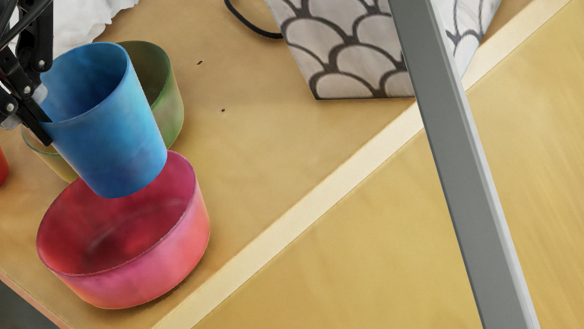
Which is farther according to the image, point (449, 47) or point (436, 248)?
point (436, 248)

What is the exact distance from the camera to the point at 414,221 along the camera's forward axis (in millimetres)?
1546

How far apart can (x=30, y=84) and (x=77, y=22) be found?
0.352 m

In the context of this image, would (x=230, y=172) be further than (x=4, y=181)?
No

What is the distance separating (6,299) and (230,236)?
0.497 meters

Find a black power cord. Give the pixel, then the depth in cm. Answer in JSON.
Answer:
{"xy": [231, 10], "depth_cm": 168.6}

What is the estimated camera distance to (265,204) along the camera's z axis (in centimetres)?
150.0

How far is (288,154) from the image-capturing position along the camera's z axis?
5.021 ft

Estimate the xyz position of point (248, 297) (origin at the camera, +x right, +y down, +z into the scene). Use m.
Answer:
(-0.029, 0.089, 1.487)

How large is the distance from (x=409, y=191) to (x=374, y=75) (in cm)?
8.5

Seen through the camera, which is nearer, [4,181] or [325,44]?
[325,44]

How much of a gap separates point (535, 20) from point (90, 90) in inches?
12.50

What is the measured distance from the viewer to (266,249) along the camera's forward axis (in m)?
1.483

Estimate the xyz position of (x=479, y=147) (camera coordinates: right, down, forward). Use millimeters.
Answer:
(74, -7, 874)

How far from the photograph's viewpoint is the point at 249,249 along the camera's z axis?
58.07 inches

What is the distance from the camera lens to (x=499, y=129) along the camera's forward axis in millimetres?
1563

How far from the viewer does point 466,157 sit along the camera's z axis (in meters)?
0.862

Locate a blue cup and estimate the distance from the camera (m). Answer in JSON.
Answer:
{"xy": [109, 162], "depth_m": 1.439}

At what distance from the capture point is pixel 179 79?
1.657 metres
